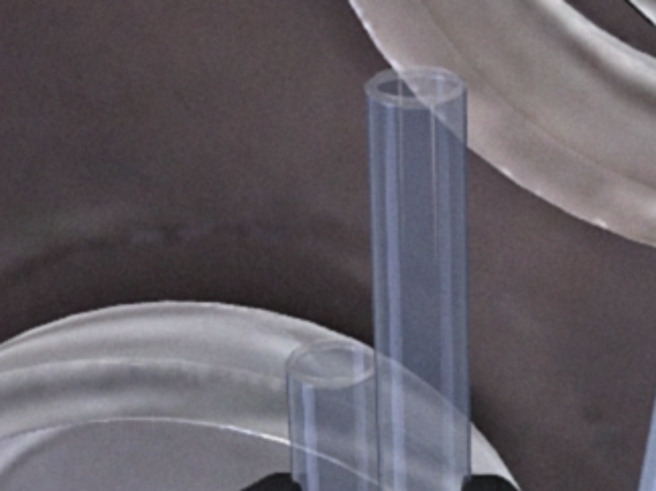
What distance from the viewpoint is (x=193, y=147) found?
0.733 ft

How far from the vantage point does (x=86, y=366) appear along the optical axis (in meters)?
0.201

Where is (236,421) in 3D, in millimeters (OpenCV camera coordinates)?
(-10, 19, 201)

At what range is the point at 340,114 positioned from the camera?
0.220 metres

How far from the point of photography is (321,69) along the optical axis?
21.8 centimetres

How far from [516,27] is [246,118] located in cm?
4.3

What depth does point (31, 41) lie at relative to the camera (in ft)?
0.721

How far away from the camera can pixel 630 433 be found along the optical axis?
235 millimetres

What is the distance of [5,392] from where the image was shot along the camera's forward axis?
0.663 feet

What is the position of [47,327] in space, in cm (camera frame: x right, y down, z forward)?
(-3.3, 1.0, 22.6)

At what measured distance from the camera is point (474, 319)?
23.0 cm

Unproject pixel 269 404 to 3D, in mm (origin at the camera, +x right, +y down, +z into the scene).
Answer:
(-6, 17, 200)

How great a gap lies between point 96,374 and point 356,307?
4.2 centimetres

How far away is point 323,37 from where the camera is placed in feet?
0.708
